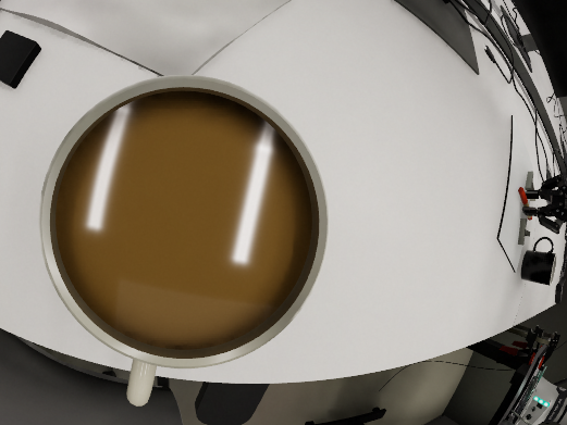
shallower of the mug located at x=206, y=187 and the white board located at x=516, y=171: The mug
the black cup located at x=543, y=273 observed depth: 41.1 cm
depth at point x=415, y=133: 26.0 cm
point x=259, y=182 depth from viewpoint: 8.4 cm
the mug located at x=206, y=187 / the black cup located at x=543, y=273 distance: 77.0 cm
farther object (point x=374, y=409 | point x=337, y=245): Point x=374, y=409
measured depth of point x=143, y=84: 5.7 cm
